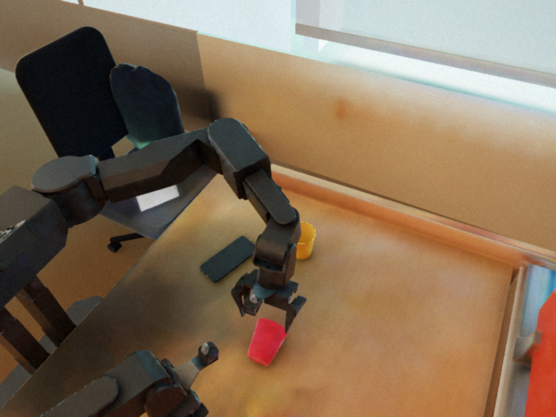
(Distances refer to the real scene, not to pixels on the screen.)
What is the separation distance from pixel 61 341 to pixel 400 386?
35.45 inches

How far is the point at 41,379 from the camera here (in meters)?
0.982

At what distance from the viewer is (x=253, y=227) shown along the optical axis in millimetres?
1276

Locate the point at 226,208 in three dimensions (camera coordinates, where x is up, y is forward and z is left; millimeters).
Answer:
(-1, 1334, 156)

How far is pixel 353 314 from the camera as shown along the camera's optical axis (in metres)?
1.065

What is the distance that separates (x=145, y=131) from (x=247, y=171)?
111.3 centimetres

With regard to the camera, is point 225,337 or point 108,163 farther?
point 225,337

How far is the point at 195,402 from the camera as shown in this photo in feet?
2.236

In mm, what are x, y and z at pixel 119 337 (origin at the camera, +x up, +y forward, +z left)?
(-308, 1048, 380)

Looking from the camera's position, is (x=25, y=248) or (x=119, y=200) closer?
(x=25, y=248)

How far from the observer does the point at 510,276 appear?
112.5cm

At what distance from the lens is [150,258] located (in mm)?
1210

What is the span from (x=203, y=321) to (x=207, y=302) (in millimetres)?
53

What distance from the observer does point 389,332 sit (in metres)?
1.028

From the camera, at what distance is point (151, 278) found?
1.164 meters

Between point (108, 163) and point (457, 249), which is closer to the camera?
point (108, 163)

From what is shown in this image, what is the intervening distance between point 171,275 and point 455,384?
0.731 meters
